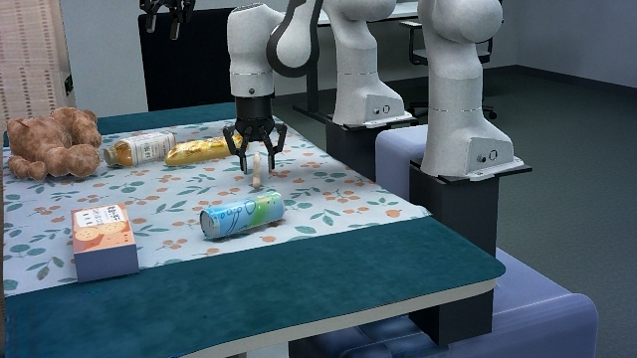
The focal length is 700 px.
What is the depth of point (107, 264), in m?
1.07
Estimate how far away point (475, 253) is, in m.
1.12
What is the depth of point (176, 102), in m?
2.96
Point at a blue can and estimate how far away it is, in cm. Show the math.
Position in the image: (213, 222)
Opposite edges: (201, 226), (284, 203)
Size in the image = sqrt((284 - 201)**2 + (226 - 203)**2) = 86 px
Real size ~ 15.3 cm
Distance from the camera = focal length * real size / size in the image = 700 * 15.3 / 86 = 124.5 cm
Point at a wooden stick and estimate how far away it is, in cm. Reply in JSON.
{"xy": [257, 156], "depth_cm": 161.5}
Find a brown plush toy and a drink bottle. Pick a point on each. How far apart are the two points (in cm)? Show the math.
Brown plush toy: pixel (51, 148), depth ~ 156.5 cm
Drink bottle: pixel (156, 151), depth ~ 165.0 cm
Gap in the image plane ~ 21.6 cm
Depth gap = 165.0 - 156.5 = 8.5 cm
Straight-line distance = sqrt(gap in the image plane**2 + depth gap**2) = sqrt(21.6**2 + 8.5**2) = 23.2 cm
